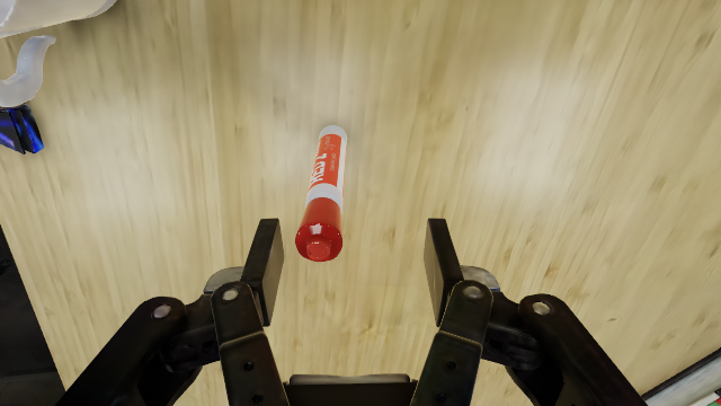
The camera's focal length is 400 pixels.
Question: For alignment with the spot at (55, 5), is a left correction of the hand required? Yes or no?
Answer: Yes.

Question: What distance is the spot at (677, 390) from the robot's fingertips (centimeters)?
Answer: 39cm.

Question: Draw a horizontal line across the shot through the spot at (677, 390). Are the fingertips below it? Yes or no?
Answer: No.

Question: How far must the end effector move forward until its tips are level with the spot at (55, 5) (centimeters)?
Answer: 4cm.

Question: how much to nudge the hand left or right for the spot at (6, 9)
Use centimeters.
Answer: 17cm left.

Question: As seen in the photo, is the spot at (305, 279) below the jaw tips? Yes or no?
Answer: Yes.

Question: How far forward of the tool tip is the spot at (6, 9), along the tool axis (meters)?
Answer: 0.08m.

